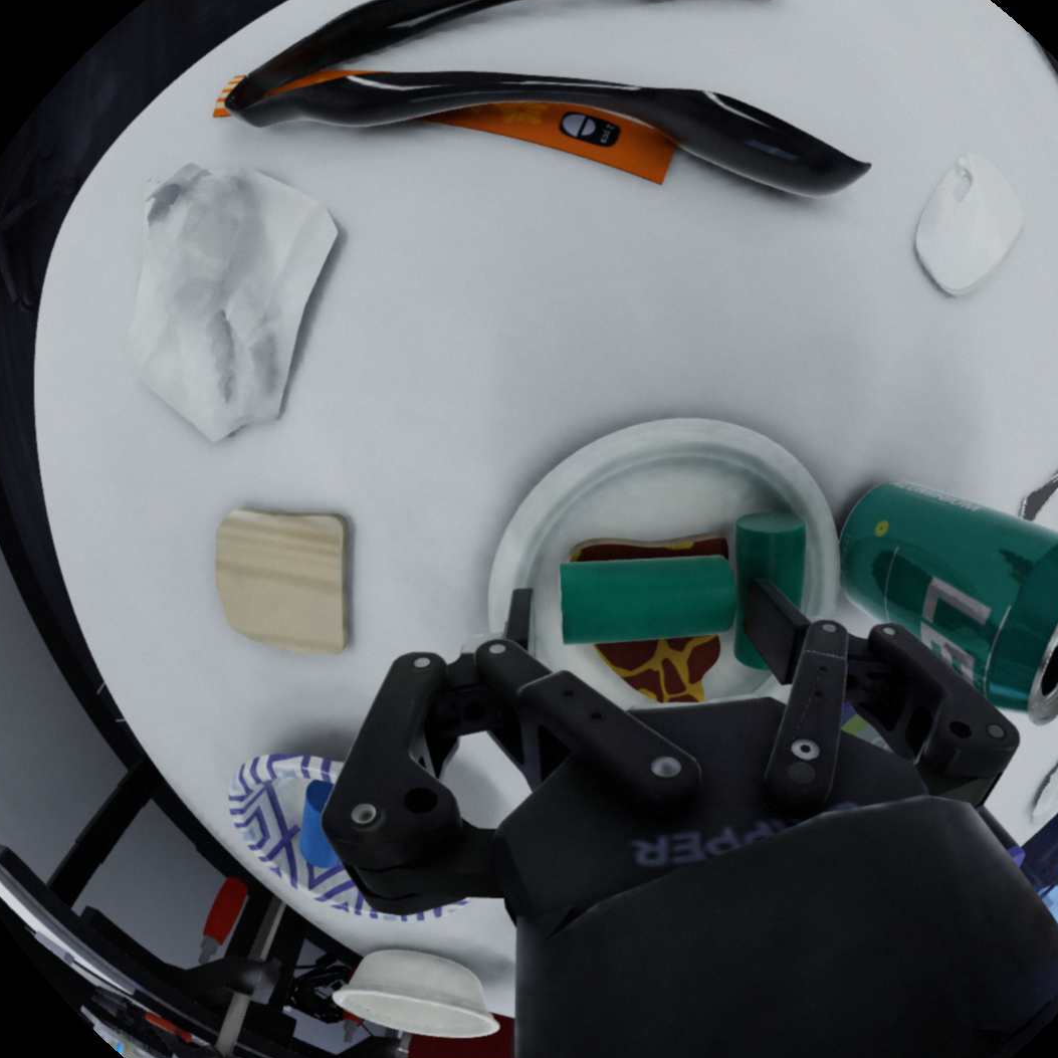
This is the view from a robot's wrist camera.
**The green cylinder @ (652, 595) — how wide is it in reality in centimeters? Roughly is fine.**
It's about 3cm across.

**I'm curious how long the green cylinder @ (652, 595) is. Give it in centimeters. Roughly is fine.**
6cm or so.

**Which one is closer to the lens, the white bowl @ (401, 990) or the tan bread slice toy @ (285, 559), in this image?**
It looks like the tan bread slice toy is nearer.

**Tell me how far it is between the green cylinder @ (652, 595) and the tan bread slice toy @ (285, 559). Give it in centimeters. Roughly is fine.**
Roughly 15cm in a straight line.

